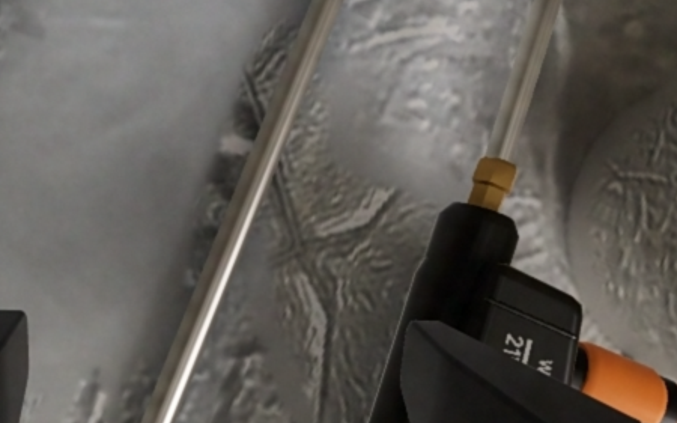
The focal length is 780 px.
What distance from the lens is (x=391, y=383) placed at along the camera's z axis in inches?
10.74

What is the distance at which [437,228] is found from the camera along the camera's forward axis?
28.4 centimetres

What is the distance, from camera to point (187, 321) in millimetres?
277

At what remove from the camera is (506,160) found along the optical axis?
11.33 inches

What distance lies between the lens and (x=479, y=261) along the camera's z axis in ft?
0.897

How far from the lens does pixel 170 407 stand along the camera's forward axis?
0.272m
